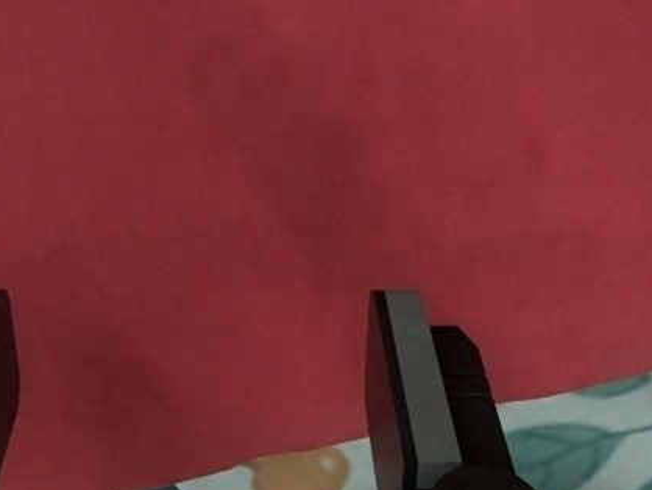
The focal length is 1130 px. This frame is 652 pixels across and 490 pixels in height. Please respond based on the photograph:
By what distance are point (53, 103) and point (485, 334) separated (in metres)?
0.081

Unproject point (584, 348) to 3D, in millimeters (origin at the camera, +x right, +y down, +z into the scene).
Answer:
(44, 18, 196)

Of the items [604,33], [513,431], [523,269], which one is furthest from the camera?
[513,431]

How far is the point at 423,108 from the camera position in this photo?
0.170 meters

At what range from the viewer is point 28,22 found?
0.158m

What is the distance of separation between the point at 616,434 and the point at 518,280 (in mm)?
102

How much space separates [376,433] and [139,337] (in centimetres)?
5.2

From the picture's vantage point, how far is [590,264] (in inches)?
7.35

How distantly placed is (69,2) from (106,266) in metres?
0.045

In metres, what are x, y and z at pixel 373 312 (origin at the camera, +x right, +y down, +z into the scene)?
(0.007, 0.009, 0.159)

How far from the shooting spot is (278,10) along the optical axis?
15.9 cm

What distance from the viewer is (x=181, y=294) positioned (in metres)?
0.186

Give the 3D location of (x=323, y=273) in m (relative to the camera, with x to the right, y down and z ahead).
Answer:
(0.000, 0.005, 0.185)

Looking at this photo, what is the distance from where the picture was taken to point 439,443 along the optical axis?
133 millimetres

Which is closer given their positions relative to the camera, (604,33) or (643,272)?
(604,33)

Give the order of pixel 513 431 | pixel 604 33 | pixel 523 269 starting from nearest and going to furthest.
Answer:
1. pixel 604 33
2. pixel 523 269
3. pixel 513 431

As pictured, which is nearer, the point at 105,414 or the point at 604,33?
the point at 604,33

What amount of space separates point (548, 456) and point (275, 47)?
15.2cm

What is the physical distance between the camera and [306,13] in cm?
16.0

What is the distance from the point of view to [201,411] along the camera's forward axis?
0.656 ft

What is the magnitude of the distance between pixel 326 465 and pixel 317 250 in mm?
106

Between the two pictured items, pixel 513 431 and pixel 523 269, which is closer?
pixel 523 269

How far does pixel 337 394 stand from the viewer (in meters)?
0.199
